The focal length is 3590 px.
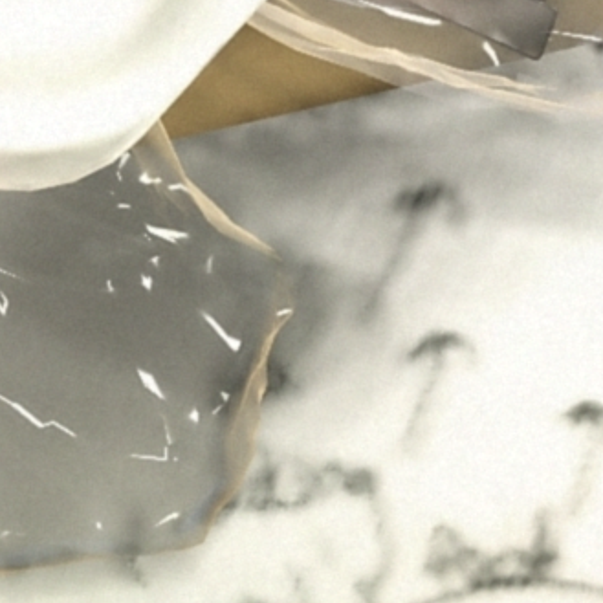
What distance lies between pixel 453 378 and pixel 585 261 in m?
0.024

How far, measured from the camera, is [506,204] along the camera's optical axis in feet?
1.582

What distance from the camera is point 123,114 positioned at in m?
0.429

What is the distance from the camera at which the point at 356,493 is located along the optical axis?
47.6 centimetres

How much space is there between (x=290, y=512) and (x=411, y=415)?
0.021 metres

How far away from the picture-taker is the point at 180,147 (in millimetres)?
489

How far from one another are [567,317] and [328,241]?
3.4 centimetres

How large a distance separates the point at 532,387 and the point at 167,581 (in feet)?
0.180

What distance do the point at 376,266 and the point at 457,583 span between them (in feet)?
0.145

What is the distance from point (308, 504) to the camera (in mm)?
476

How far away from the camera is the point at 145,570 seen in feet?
1.561

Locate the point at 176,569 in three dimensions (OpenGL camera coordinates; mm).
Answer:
(-17, -35, -476)

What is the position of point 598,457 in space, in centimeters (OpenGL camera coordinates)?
(3.9, -2.1, -47.4)

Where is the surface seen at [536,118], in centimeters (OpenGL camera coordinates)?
(3.2, 2.5, -48.4)

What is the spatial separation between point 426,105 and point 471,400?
0.041 metres

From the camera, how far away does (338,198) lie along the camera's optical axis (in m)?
0.485

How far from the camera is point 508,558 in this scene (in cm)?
47.3

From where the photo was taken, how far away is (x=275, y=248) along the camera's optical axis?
48.4 cm
